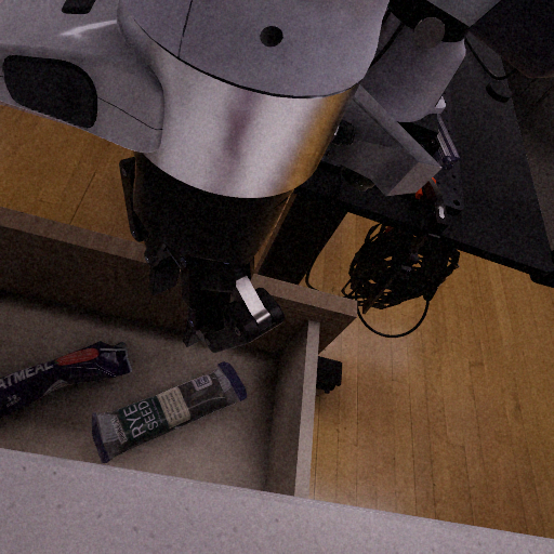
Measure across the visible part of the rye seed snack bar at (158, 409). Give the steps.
Actual size: about 15.0 cm
Endpoints: (93, 440), (236, 374)
Size in the image = sqrt((236 - 93)^2 + (440 - 374)^2) = 157 px
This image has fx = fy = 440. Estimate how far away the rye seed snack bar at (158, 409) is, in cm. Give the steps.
Depth = focal length * actual size / size in the image = 440 * 15.0 / 157 = 42.0 cm
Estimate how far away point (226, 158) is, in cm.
14.9
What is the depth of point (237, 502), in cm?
26.8
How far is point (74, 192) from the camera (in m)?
1.351
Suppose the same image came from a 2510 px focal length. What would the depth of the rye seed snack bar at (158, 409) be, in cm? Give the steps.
Depth = focal length * actual size / size in the image = 2510 * 15.0 / 157 = 239.8 cm
